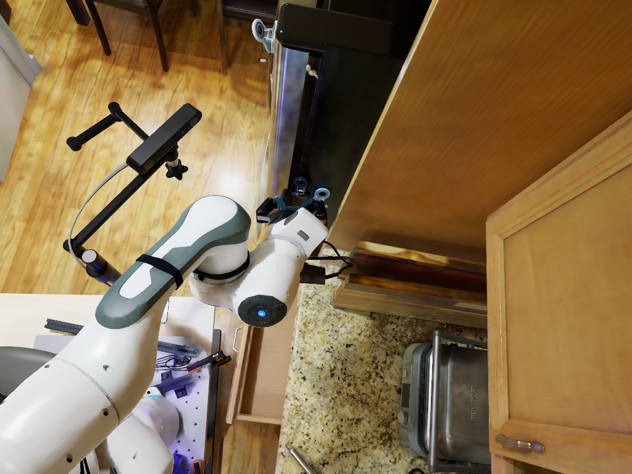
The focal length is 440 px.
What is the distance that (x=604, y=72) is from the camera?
0.525m

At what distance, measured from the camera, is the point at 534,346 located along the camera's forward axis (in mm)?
687

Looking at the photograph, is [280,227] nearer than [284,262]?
No

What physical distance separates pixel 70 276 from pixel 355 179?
1802mm

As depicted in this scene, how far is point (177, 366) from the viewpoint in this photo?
116.6 cm

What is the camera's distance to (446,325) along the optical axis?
1.338 meters

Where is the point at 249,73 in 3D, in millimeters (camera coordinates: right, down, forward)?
(-399, -977, 2609)

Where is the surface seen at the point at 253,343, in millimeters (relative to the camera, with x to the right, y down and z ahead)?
(-200, 344, 1412)

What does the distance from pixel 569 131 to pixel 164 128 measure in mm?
681

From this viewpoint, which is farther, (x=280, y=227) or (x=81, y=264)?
(x=81, y=264)

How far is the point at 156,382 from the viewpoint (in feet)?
3.811

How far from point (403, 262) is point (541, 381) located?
0.462 metres

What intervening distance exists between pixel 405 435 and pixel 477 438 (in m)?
0.185

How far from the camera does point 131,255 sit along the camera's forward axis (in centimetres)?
217.3

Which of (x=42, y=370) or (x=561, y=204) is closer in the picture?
(x=42, y=370)

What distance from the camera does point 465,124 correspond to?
653mm

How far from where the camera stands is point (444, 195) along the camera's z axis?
0.875 meters
